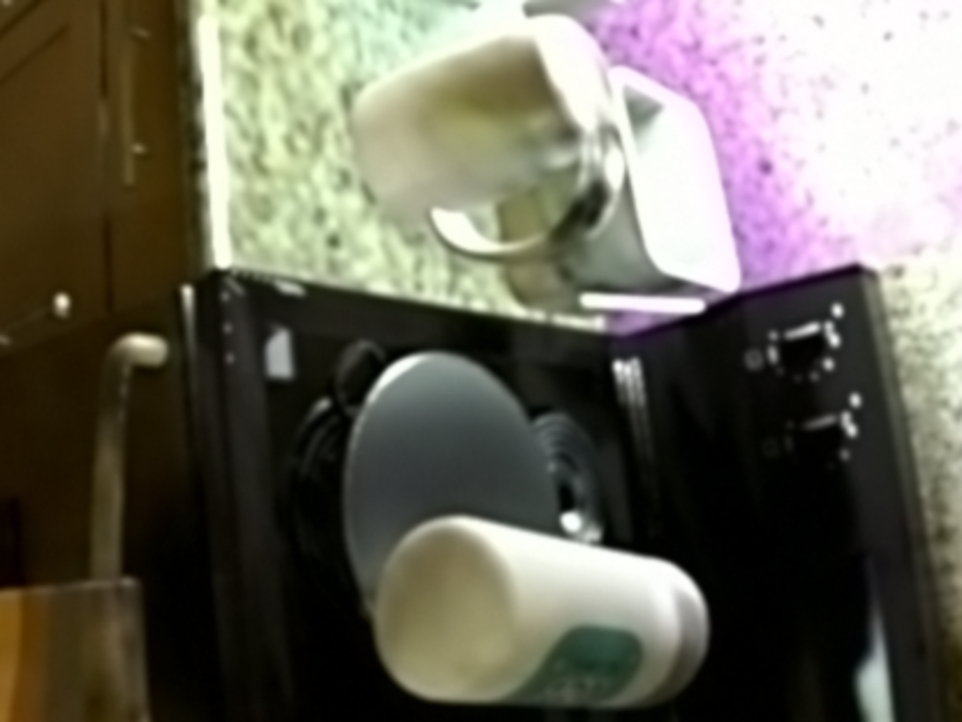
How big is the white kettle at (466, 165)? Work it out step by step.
Physical size: about 24.2 cm
Opposite edges: (375, 196), (619, 114)
Size in the image = sqrt((619 - 375)^2 + (196 - 114)^2) = 257 px
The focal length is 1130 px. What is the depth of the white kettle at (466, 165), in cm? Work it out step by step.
Depth = focal length * physical size / size in the image = 1130 * 24.2 / 257 = 106.4 cm
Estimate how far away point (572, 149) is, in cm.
97.8
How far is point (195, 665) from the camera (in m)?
0.773
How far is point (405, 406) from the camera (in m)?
0.841
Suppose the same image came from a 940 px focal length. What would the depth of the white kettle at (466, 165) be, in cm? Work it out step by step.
Depth = focal length * physical size / size in the image = 940 * 24.2 / 257 = 88.5 cm
